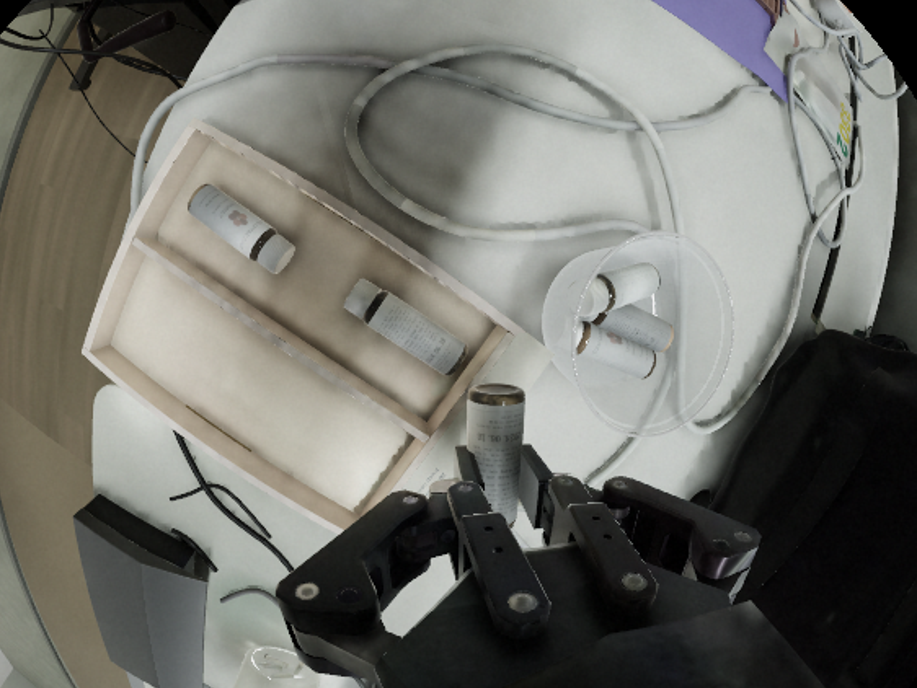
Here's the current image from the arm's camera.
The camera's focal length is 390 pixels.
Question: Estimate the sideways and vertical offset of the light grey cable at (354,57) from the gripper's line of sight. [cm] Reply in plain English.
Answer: Go 7.4cm left and 23.8cm up.

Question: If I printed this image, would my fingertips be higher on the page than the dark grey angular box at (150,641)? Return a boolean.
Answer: True.

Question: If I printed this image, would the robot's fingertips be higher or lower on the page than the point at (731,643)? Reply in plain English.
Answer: In the image, the robot's fingertips appear higher than the point at (731,643).

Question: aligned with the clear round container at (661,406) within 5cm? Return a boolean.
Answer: False

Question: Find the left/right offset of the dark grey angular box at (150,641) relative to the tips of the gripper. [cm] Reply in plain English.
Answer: Approximately 33.3cm left.

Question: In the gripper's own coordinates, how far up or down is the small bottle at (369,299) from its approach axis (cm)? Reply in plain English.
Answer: Go 7.2cm up.

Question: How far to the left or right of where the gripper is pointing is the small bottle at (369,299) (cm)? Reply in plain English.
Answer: It comes to 6.0cm left.

